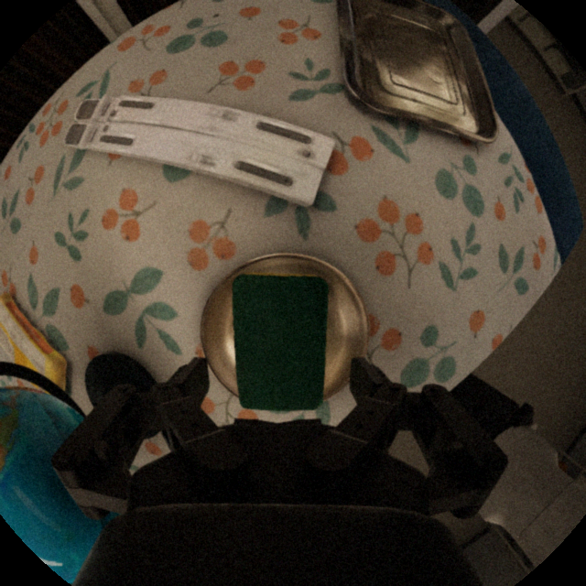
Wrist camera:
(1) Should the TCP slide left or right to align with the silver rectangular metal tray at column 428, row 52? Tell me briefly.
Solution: Looks like right.
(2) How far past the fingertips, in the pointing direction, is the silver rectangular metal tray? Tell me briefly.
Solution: 0.060 metres forward.
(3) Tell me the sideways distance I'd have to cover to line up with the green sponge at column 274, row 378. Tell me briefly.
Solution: Close to 0.004 metres to the left.
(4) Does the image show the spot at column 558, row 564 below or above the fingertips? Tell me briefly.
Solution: In the image, the spot at column 558, row 564 is below the fingertips.
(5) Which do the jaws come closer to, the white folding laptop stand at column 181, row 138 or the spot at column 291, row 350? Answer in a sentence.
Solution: The spot at column 291, row 350 is nearer.
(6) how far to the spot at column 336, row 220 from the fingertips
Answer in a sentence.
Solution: That's about 0.126 metres.
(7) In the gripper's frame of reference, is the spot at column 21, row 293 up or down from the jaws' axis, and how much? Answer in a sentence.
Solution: In the gripper's frame, the vertical correction needed to align with the spot at column 21, row 293 is 0.040 metres up.
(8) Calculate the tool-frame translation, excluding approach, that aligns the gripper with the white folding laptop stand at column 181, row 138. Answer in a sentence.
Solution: In the gripper's own frame, pointing the fingers straight at the white folding laptop stand at column 181, row 138 calls for a shift of 0.081 metres to the left and 0.169 metres up.
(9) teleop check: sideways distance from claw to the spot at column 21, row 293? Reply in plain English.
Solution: 0.338 metres to the left to line up with the spot at column 21, row 293.
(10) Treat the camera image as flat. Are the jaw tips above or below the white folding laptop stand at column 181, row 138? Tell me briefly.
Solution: The jaw tips appear below the white folding laptop stand at column 181, row 138 in the camera image.
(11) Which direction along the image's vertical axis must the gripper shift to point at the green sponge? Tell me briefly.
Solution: Should be down.
